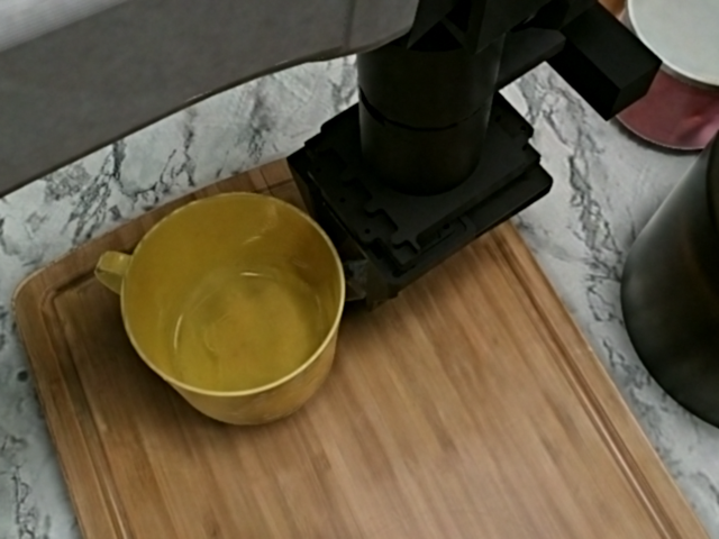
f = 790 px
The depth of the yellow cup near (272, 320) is 18.1 inches.
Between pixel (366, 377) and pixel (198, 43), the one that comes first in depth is pixel (198, 43).
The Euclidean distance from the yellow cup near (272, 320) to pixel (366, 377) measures 2.5 inches.
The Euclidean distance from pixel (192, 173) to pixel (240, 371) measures 6.0 inches.
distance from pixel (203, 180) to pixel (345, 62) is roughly 5.4 inches
